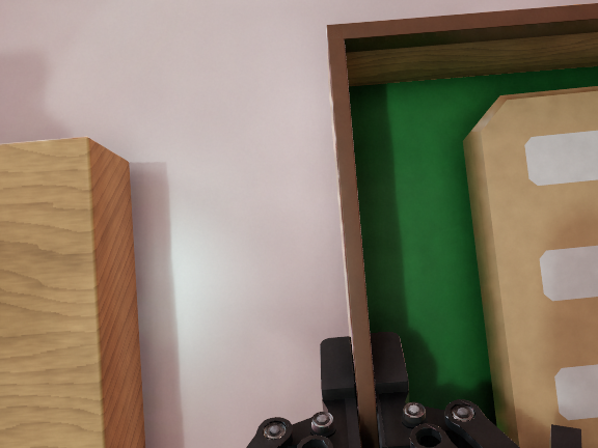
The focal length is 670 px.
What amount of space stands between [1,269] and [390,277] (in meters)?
0.103

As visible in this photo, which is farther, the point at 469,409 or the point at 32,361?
the point at 32,361

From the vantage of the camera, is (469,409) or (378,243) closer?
(469,409)

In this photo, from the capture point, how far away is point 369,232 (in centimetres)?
18.9

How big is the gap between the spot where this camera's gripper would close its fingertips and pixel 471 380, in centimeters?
3.6

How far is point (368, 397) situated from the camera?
148 mm

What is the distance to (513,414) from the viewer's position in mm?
167

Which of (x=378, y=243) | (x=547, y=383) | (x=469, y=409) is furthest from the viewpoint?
(x=378, y=243)

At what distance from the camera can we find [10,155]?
0.592 feet

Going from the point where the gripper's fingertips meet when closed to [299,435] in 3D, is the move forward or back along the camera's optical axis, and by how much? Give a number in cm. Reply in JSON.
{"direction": "back", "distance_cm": 2.7}

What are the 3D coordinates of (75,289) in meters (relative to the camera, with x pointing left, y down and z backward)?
(0.058, 0.017, -0.176)

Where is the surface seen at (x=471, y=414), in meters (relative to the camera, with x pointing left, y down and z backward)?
(-0.036, 0.040, -0.140)

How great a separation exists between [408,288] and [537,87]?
0.226ft

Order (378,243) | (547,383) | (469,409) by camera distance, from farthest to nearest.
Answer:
1. (378,243)
2. (547,383)
3. (469,409)

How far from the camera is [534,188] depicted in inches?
6.75

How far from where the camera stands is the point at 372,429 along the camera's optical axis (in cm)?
14.8

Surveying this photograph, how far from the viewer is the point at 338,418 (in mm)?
147

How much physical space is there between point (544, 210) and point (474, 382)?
0.051 metres

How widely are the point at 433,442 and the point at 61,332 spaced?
0.097 meters

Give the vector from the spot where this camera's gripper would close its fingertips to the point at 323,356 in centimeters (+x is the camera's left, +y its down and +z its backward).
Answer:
(1.0, -0.3, 1.1)

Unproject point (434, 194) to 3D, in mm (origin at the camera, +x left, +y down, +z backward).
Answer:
(-39, -8, -189)

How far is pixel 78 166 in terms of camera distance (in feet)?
0.587

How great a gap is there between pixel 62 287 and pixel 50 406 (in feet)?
0.098

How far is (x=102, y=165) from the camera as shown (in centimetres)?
18.8

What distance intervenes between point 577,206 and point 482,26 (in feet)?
0.175

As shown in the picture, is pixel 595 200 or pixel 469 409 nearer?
pixel 469 409

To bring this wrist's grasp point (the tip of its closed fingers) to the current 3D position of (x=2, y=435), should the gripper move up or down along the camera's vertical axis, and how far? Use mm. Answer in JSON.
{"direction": "down", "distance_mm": 19}
